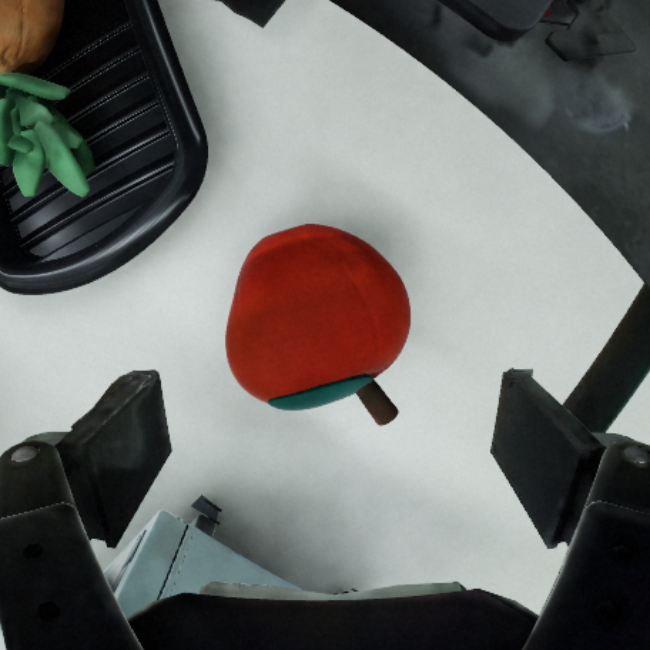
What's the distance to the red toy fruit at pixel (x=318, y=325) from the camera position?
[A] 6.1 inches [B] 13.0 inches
[A]
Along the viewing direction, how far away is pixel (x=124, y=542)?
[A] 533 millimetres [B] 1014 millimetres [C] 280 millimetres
[C]
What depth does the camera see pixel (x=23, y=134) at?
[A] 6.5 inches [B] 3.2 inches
[A]
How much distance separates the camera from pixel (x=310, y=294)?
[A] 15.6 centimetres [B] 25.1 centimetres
[A]
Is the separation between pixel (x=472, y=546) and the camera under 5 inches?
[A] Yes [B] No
[B]
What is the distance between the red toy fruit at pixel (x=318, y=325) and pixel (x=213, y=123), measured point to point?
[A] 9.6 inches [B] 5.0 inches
[B]
